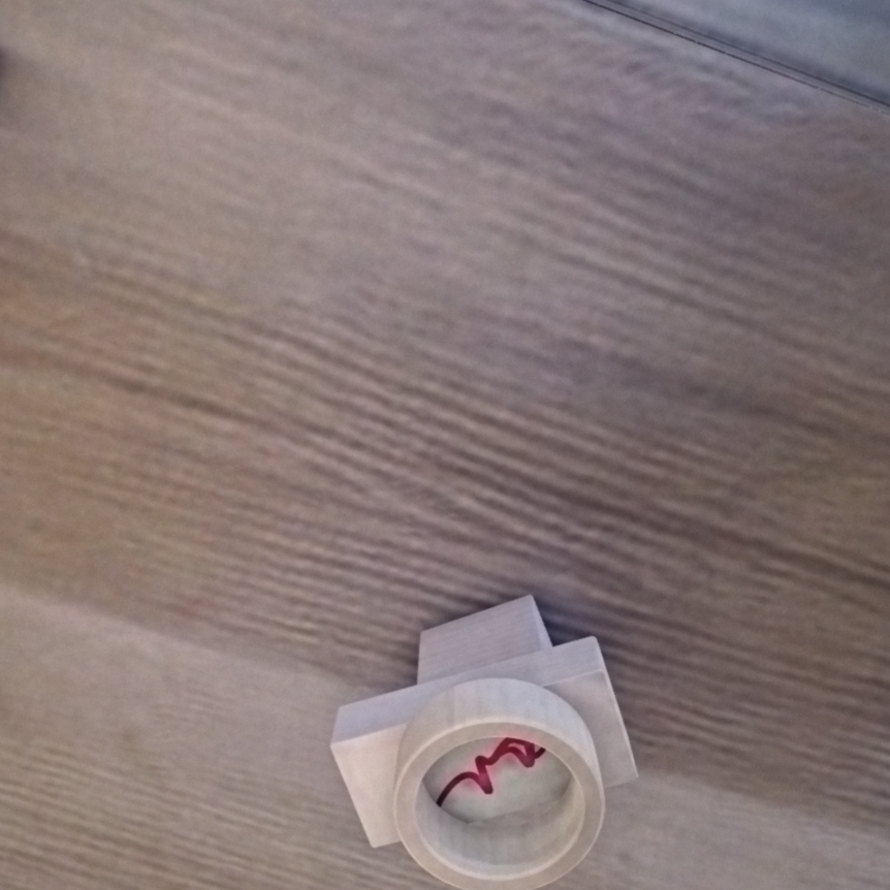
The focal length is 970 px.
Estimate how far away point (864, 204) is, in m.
0.215
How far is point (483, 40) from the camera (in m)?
0.206
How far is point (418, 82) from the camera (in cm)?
20.9
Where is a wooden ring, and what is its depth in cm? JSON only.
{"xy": [576, 821], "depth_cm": 19.5}
